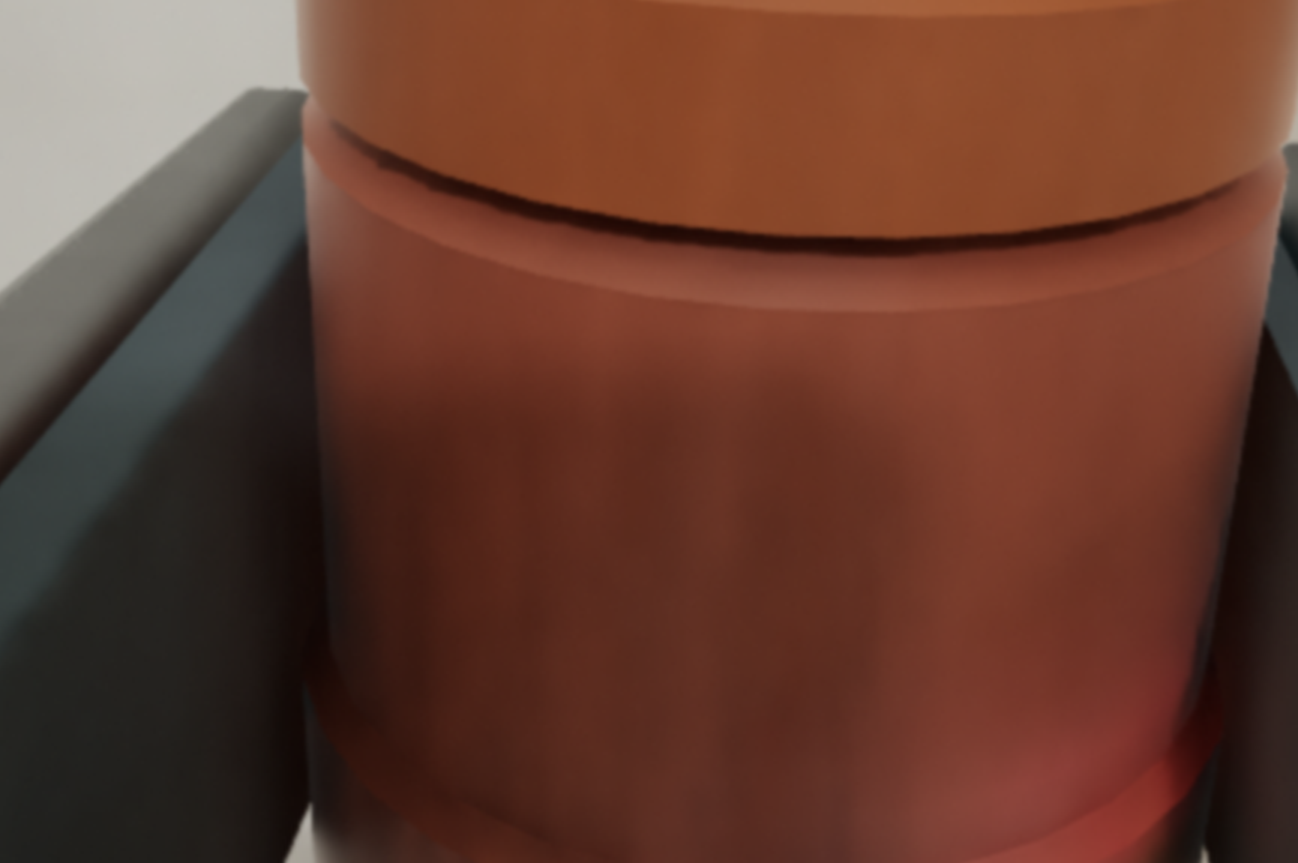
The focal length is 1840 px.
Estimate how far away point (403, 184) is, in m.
0.05
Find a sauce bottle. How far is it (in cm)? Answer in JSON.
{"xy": [678, 450], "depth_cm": 5.0}
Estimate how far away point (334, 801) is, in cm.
6.3
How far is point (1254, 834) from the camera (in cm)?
6.0
